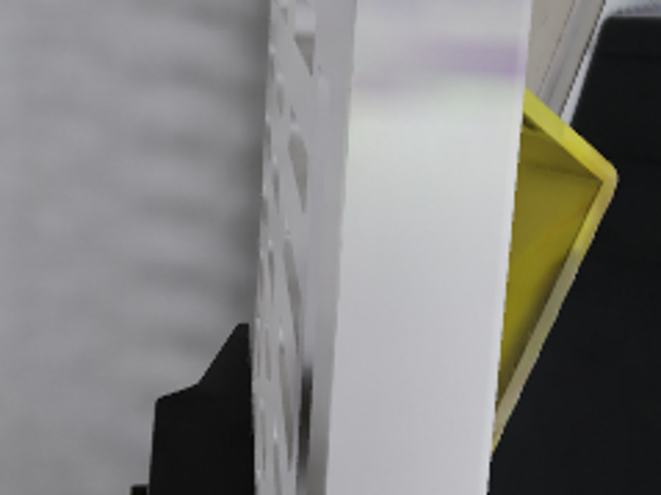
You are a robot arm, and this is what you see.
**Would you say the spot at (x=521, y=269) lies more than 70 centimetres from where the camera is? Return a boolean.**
true

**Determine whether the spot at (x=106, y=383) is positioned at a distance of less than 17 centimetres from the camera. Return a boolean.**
false

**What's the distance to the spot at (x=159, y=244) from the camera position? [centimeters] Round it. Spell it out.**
forty-one centimetres

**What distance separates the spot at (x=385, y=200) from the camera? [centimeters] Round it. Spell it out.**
twelve centimetres

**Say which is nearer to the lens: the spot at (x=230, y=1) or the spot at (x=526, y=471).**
the spot at (x=230, y=1)

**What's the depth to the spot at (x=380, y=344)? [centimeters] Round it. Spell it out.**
twelve centimetres

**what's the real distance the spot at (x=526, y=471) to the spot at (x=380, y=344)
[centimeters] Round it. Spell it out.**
one hundred ninety centimetres

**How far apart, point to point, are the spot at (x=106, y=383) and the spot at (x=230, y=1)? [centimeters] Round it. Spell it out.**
thirteen centimetres

